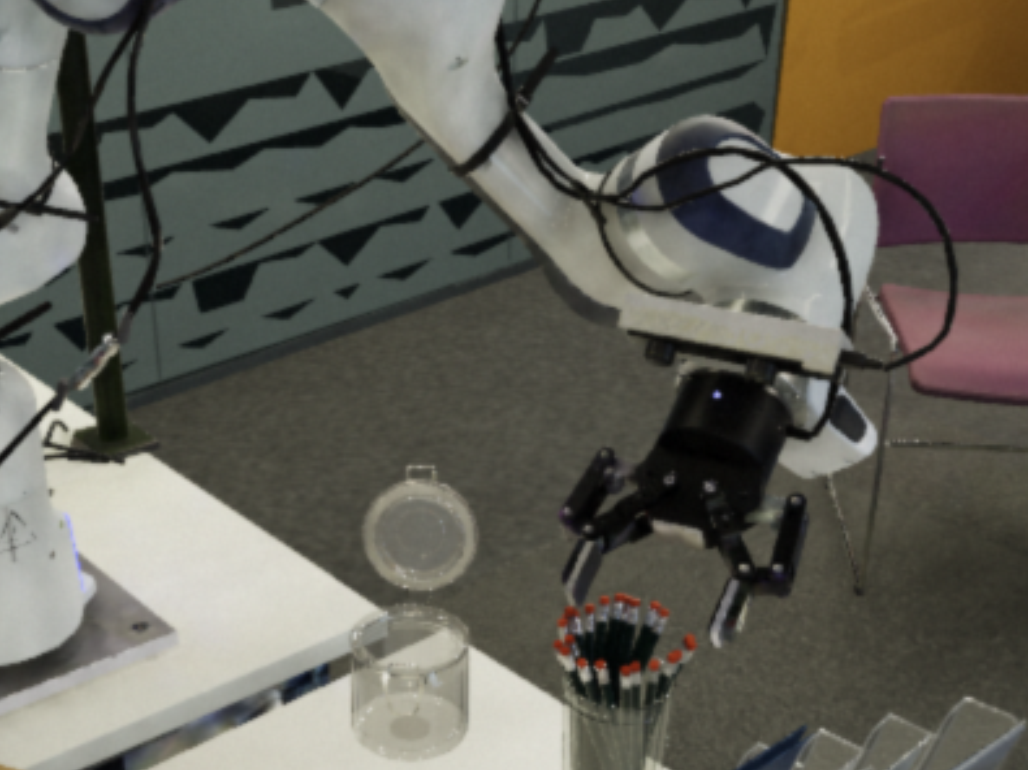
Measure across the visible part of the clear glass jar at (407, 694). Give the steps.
Actual size ~ 12.8 cm
Endpoints: (406, 762), (410, 606)
Size in pixels = sqrt((410 - 406)**2 + (762 - 606)**2) = 156 px
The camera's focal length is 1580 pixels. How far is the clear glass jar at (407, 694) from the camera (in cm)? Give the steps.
Distance from the camera = focal length * actual size / size in pixels = 1580 * 12.8 / 156 = 129.6 cm
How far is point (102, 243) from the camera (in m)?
1.595
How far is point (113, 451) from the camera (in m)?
1.687
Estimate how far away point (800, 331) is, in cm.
90.1
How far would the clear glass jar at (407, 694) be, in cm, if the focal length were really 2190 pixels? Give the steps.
Distance from the camera = focal length * actual size / size in pixels = 2190 * 12.8 / 156 = 179.7 cm
